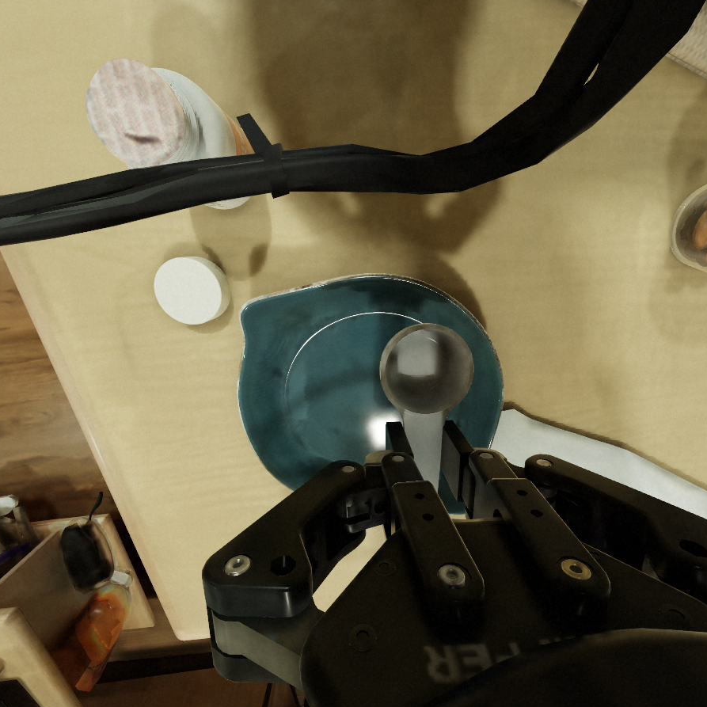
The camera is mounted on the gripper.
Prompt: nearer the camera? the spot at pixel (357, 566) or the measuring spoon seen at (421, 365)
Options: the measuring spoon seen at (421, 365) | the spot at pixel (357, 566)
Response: the measuring spoon seen at (421, 365)

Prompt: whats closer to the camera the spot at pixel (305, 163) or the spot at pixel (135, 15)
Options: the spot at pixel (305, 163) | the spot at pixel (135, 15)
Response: the spot at pixel (305, 163)

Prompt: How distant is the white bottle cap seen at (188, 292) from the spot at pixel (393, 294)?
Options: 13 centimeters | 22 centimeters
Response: 13 centimeters

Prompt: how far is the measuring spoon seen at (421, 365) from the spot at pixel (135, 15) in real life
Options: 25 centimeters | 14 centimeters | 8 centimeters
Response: 25 centimeters

